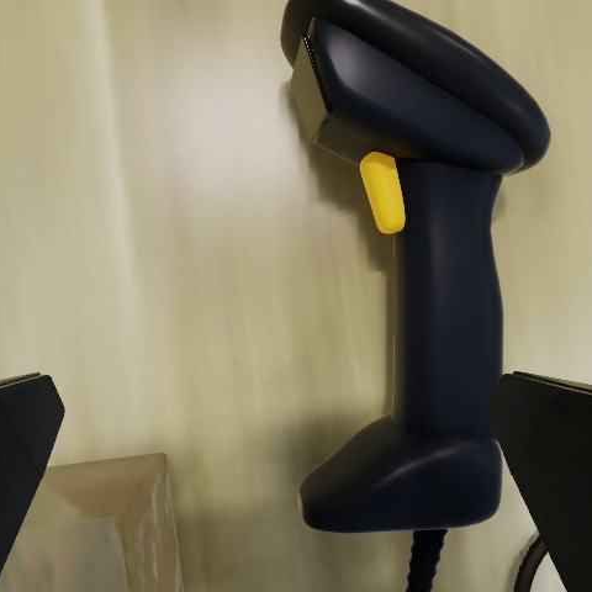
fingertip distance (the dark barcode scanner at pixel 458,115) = 10.0cm.
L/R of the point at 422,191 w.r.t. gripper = Right.
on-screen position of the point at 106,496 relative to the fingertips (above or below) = Below.
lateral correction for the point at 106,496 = Left.
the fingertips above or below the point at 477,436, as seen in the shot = Above.
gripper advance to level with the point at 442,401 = 3.7cm.
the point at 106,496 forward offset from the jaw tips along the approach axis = 1.6cm.
